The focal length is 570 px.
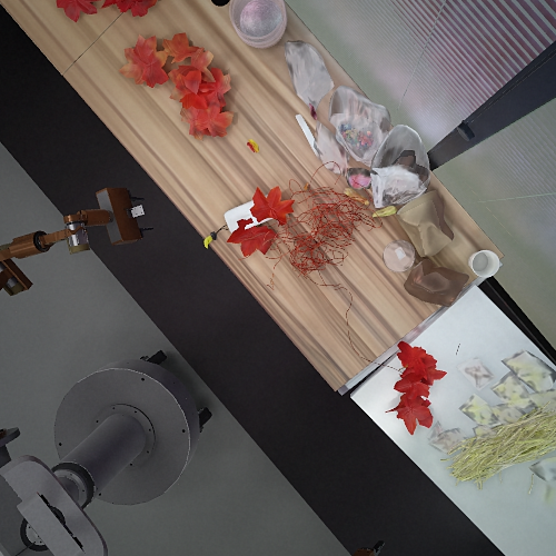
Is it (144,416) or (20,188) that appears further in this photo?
(20,188)

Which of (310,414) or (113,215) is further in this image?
(310,414)

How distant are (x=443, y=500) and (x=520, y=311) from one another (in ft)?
2.823

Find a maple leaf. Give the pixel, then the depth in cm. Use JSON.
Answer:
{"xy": [225, 80], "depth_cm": 154.0}

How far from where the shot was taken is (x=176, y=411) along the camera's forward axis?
2.131 meters

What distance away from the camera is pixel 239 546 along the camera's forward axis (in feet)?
8.261

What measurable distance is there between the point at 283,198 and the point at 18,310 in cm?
155.3

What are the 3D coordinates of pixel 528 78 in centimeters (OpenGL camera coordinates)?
(30.9, 24.6, -70.0)

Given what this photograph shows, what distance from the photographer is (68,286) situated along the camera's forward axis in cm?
249.5

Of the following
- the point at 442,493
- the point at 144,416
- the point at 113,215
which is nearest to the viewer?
the point at 113,215

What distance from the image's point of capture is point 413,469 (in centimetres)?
238.4

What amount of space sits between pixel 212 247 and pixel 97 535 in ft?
2.577

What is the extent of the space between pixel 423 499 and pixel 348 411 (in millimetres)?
486

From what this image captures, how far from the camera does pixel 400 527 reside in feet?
7.925

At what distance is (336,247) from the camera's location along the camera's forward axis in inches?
61.75

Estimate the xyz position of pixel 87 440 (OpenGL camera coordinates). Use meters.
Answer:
(-0.642, -0.548, -1.909)

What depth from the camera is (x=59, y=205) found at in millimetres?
2461

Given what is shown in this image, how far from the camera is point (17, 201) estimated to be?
8.152 feet

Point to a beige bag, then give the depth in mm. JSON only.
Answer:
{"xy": [419, 215], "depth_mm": 1490}
